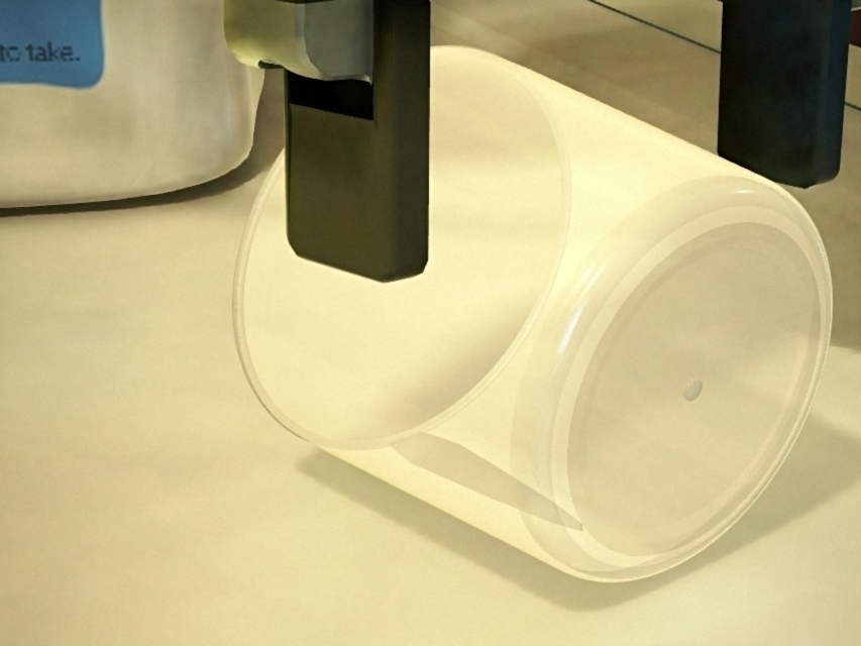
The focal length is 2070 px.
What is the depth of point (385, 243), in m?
0.267
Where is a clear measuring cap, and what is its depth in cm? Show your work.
Pixel: (599, 364)
Opposite edges: (432, 505), (627, 115)
Span in the image = sqrt((627 - 432)^2 + (505 - 115)^2) = 436 px
Physical span: about 6.0 cm
Depth = focal length * physical span / span in the image = 2070 * 6.0 / 436 = 28.5 cm
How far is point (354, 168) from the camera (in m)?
0.268
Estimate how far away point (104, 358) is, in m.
0.359
